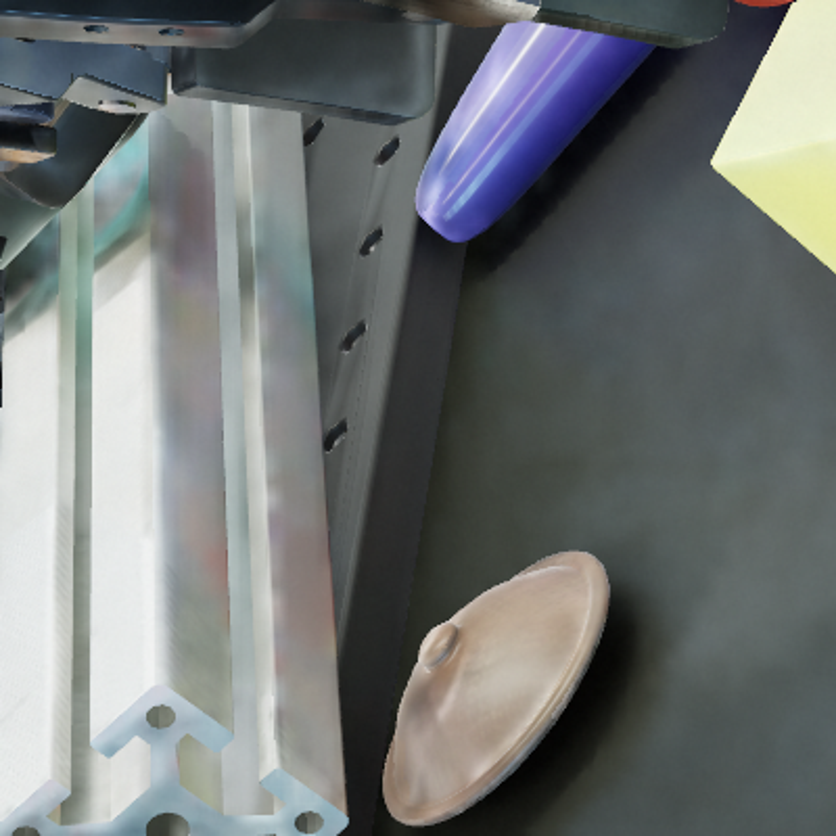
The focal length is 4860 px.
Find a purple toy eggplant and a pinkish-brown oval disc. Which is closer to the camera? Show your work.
Purple toy eggplant: pixel (521, 122), depth ≈ 84.4 cm
Pinkish-brown oval disc: pixel (548, 619), depth ≈ 73.4 cm
Depths: 73.4 < 84.4
Closer to the camera: pinkish-brown oval disc
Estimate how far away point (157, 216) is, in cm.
84.0
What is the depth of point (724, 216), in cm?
80.0
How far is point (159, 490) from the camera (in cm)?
76.9
